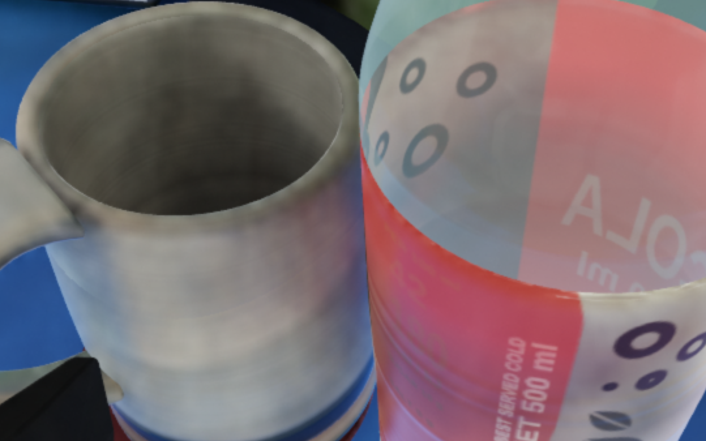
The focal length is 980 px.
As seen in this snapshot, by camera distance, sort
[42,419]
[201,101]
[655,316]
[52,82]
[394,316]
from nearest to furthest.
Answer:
[42,419] → [655,316] → [394,316] → [52,82] → [201,101]

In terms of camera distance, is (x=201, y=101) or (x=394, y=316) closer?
(x=394, y=316)

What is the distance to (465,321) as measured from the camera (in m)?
0.14

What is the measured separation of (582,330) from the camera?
13.1 centimetres

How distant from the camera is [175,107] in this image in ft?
0.84

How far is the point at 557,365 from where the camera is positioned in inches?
5.42

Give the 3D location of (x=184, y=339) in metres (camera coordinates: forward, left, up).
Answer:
(0.213, 0.036, -0.026)

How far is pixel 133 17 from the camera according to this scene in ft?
0.76

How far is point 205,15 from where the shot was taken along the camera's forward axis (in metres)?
0.23

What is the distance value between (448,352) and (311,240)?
0.214 ft

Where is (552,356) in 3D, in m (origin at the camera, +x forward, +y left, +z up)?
(0.136, -0.028, -0.019)

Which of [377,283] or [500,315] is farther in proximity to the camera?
[377,283]

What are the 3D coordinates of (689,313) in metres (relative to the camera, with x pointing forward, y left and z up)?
(0.131, -0.045, -0.012)

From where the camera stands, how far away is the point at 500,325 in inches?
5.29

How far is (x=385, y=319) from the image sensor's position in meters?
0.16

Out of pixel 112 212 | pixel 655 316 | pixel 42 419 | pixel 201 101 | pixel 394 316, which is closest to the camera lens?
pixel 42 419

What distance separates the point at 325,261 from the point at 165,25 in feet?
0.23

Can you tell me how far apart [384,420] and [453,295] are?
65mm

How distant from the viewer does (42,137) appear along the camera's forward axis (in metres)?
0.21

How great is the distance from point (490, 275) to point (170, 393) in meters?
0.12

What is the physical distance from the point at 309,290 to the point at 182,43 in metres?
0.07

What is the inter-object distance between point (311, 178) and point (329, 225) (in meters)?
0.01
